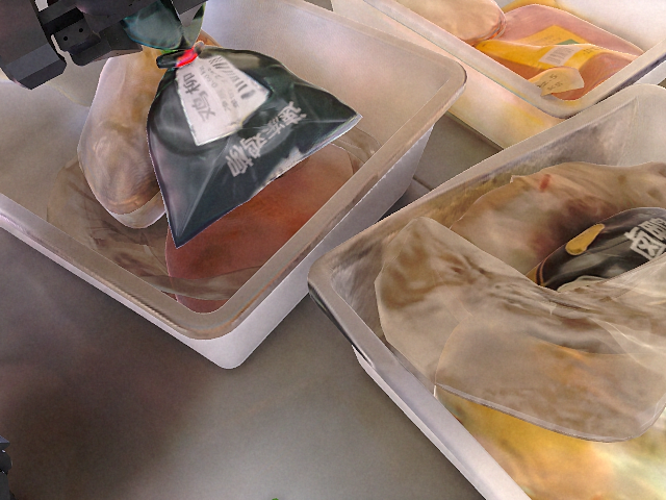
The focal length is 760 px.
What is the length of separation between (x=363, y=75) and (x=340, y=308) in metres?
0.313

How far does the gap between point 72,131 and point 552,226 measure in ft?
1.925

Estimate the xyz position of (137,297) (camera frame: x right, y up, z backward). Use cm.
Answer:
(-14.7, -3.6, -57.2)

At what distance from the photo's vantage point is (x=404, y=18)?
2.788 feet

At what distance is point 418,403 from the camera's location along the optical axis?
542 mm

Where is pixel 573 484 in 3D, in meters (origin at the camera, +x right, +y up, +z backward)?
(0.171, -0.167, -0.542)

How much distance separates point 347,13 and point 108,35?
0.484 metres

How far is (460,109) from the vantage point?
35.54 inches

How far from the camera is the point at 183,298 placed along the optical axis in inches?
27.73

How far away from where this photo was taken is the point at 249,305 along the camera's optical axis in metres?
0.564

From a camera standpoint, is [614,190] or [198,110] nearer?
[198,110]

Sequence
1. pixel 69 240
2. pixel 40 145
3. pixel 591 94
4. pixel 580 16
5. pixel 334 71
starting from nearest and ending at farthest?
pixel 69 240
pixel 591 94
pixel 334 71
pixel 40 145
pixel 580 16

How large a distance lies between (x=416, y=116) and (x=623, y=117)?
221 mm

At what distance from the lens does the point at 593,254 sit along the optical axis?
0.577 metres

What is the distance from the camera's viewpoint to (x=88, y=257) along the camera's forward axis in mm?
597

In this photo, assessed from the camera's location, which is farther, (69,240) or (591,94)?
(591,94)

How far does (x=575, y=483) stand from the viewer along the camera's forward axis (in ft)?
1.777
